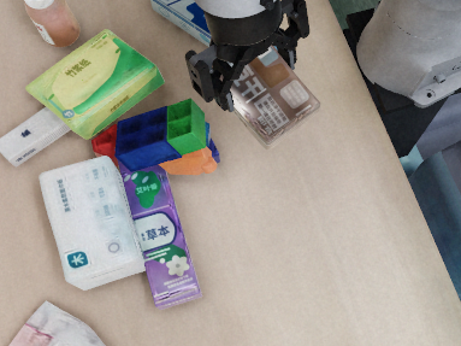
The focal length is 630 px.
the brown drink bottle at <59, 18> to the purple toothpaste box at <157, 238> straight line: 33 centimetres
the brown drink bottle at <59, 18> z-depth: 86 centimetres
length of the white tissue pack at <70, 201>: 16 centimetres
